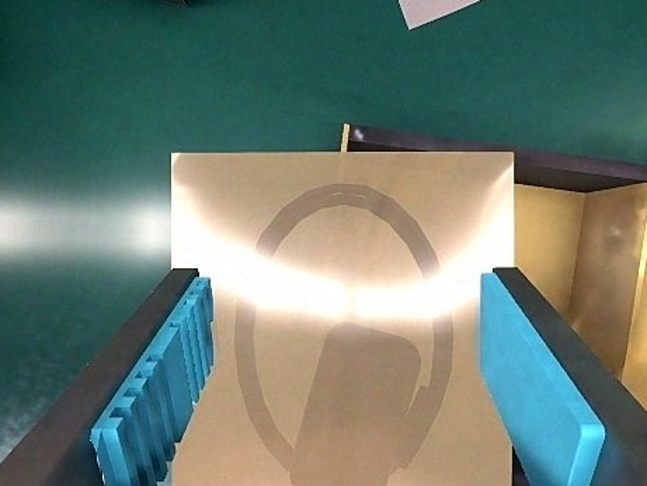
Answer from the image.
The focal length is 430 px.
The beige square packet near x=309, y=299 is at a depth of 0.097 m.
The scene depth at the spot at x=211, y=299 is 0.100 m.
The Euclidean distance from the spot at x=157, y=21 to the beige square packet near x=309, y=299 measures 0.125 m.
The photo places the spot at x=357, y=51 at a depth of 0.156 m.
